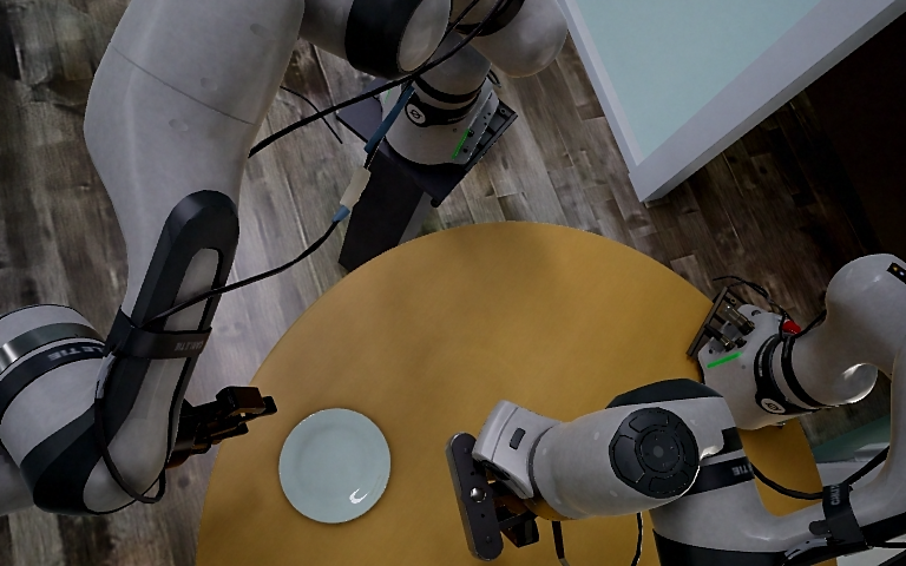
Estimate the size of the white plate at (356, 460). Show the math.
Actual size ~ 15.7 cm
Opposite edges: (293, 506), (376, 424)
Size in pixels = sqrt((376 - 293)**2 + (506 - 424)**2) = 117 px
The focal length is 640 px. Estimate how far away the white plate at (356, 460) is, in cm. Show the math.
Distance = focal length * actual size / size in pixels = 640 * 15.7 / 117 = 85.9 cm
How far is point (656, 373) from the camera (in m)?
1.10
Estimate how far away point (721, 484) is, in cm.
53.4
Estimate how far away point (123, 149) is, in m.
0.42
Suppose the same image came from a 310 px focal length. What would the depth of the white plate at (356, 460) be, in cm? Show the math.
Distance = focal length * actual size / size in pixels = 310 * 15.7 / 117 = 41.6 cm
